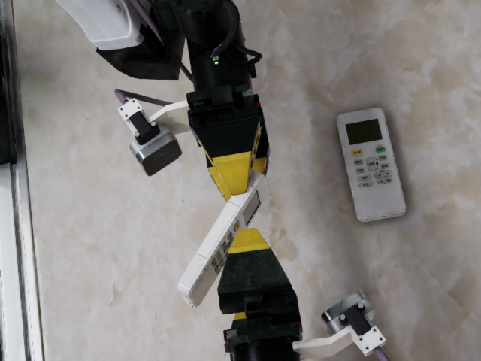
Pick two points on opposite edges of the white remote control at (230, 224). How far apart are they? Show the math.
Real span ≈ 12.8 cm
Endpoints: (187, 296), (262, 174)
Span in pixels = √((262 − 187)² + (296 − 174)²) = 143 px
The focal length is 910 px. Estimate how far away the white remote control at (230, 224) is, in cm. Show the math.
Depth = focal length × real span / span in pixels = 910 × 12.8 / 143 = 81.5 cm
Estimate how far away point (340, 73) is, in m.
1.072
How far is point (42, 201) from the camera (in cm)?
105.0
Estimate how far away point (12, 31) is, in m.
1.144
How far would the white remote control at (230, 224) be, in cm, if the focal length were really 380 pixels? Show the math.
Depth = focal length × real span / span in pixels = 380 × 12.8 / 143 = 34.0 cm
